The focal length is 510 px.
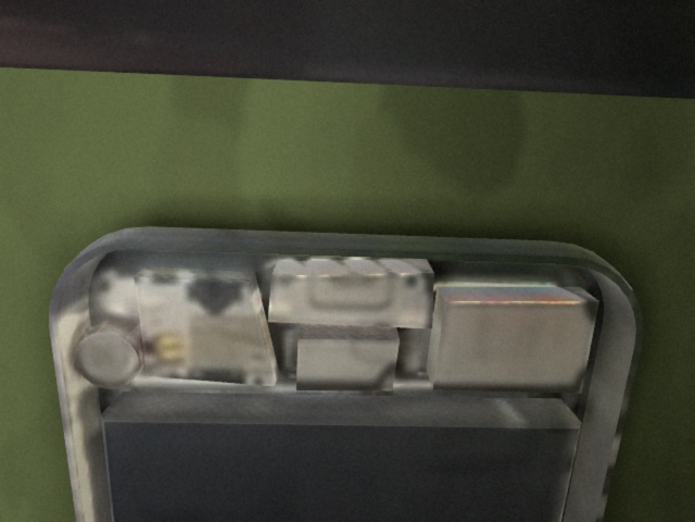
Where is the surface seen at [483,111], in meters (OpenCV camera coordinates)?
(0.017, -0.018, 0.063)

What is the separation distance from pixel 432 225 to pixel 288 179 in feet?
0.065

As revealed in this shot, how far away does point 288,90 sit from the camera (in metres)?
0.062

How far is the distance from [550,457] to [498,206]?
3.3 cm

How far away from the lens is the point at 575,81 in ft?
0.211

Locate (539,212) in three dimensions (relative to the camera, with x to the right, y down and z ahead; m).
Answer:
(0.025, -0.006, 0.068)

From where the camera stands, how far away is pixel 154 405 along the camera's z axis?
67 millimetres

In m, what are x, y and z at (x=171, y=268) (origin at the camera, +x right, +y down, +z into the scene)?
(-0.023, 0.001, 0.066)

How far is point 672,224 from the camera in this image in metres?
0.068

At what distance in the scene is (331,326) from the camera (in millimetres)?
68

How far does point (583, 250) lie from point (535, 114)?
0.058ft

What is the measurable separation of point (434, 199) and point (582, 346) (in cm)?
2.6

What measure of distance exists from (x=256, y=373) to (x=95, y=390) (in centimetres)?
2.4

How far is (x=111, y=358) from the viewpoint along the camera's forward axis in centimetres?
6.5

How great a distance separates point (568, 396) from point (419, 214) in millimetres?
34

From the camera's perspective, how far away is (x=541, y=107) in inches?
2.49

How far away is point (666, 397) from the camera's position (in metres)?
0.077

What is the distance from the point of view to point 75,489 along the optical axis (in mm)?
68
